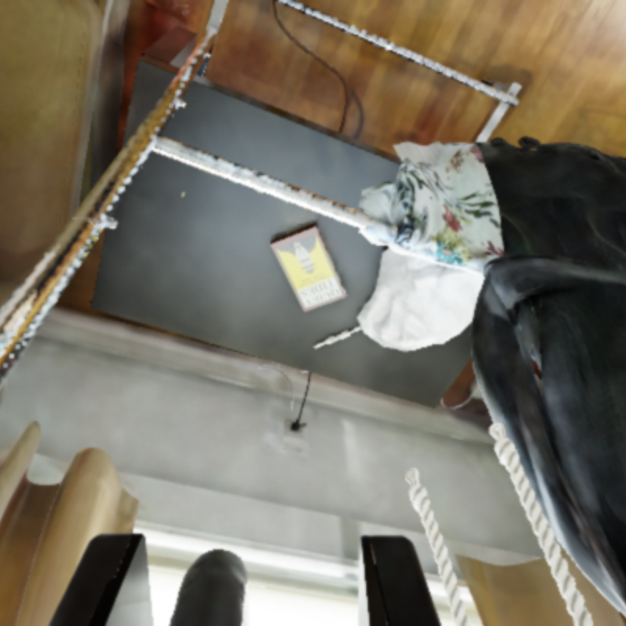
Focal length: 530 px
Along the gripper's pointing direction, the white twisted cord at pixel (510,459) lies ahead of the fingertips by 29.6 centimetres.
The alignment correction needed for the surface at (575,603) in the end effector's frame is 17.8 centimetres to the right and 19.9 centimetres down.
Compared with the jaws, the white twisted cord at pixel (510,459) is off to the right.
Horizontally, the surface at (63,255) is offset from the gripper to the left.
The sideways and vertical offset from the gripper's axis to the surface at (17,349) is 14.1 centimetres to the left and 3.9 centimetres down.
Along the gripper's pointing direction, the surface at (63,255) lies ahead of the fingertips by 27.9 centimetres.
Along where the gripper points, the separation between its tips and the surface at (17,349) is 20.1 centimetres.
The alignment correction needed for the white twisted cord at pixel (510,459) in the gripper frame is 17.8 centimetres to the right and 16.6 centimetres down.
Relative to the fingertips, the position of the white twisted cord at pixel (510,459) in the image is higher.
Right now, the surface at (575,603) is 32.8 centimetres from the gripper tips.
